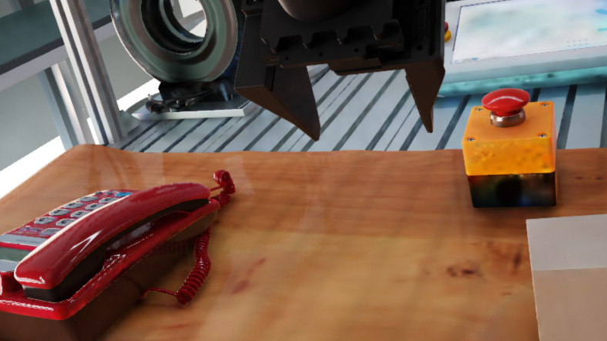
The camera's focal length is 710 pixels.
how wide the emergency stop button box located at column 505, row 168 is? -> 8.1 cm
